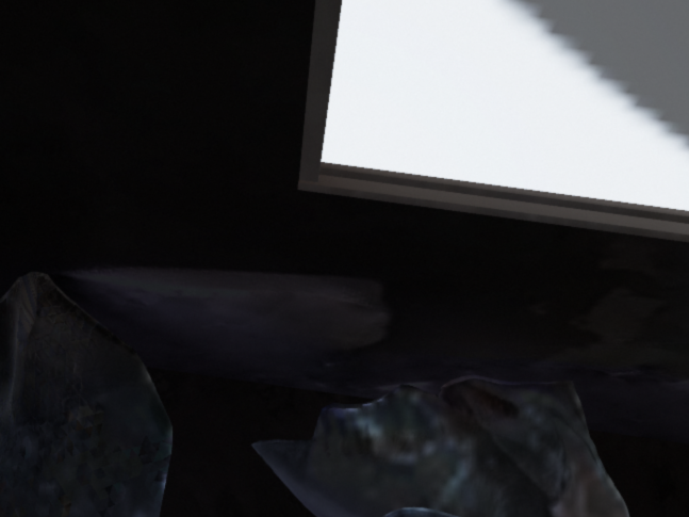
the crumpled sack near (21, 491) range from camera: 531 mm.
the point at (108, 484) camera depth: 563 mm.
distance from the point at (125, 446) to the point at (108, 484): 29 mm.
